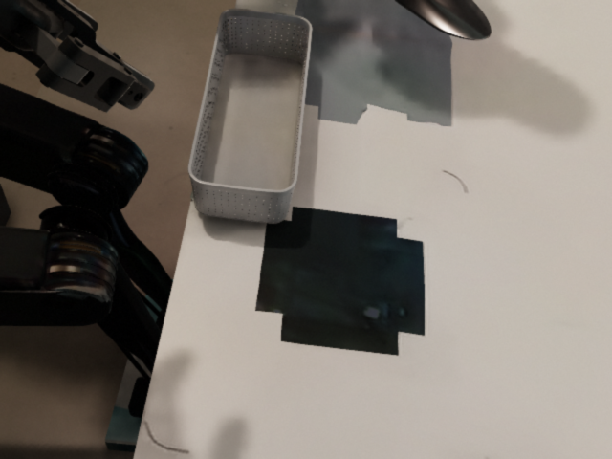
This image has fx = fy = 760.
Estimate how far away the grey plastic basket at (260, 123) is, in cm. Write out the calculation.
Actual size ≈ 10.0 cm
Edges: (200, 109), (302, 121)
Apparent size = √((302 − 200)² + (121 − 109)²) = 103 px
Distance = focal length × actual size / apparent size = 760 × 10.0 / 103 = 73.8 cm
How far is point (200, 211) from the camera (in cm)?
72.6
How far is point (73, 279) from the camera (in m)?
0.924
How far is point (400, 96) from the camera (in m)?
0.851
